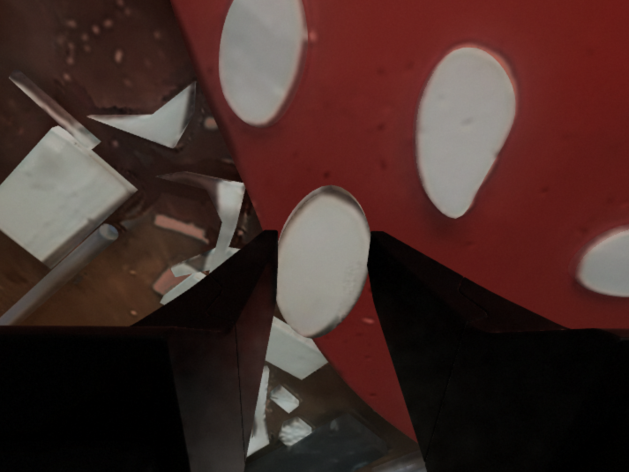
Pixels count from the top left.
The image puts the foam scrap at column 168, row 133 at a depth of 13.9 cm.
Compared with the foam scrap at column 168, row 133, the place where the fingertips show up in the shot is lower.
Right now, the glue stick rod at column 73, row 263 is 11.9 cm from the gripper tips.
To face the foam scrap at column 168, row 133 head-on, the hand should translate 5.6 cm left and 2.5 cm up.
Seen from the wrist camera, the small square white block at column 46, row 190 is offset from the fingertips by 11.1 cm left.
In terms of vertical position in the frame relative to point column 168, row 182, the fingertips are further down.
